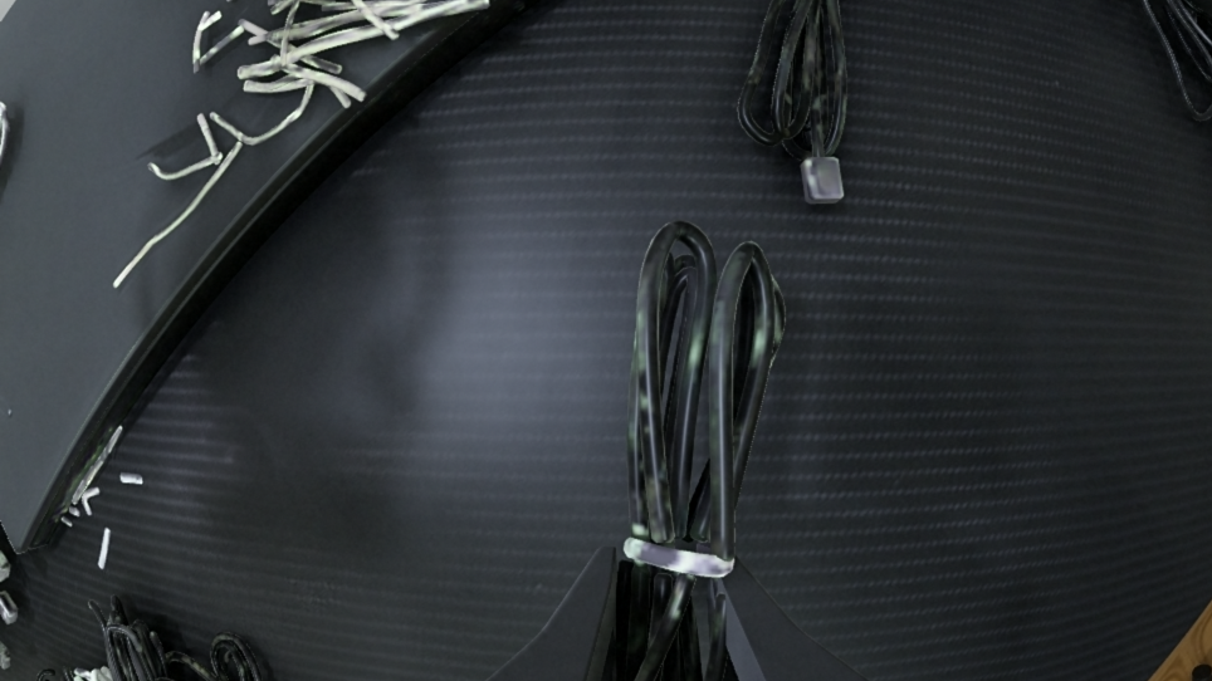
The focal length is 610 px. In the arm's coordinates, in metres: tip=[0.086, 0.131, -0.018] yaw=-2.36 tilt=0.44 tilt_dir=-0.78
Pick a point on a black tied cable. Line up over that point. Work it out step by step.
Black tied cable: pixel (145, 648)
Going straight down, the gripper lands at: (657, 501)
Offset right in the image: about -0.190 m
Offset up in the image: about -0.069 m
Image right, in the arm's axes = (cos(yaw), sin(yaw)) = (cos(-2.36), sin(-2.36)) = (-0.710, -0.704)
Image up, in the arm's axes = (-sin(yaw), cos(yaw)) = (0.704, -0.710)
Move = offset right * image right + offset up * image up = -0.190 * (-0.710, -0.704) + (-0.069) * (0.704, -0.710) = (0.086, 0.183) m
Goal = tip + move = (0.086, 0.131) + (0.086, 0.183) = (0.172, 0.314) m
Distance to move = sqrt(0.086^2 + 0.183^2) = 0.202 m
Lined up to begin with (within 0.02 m)? 0.202 >= 0.02, so no
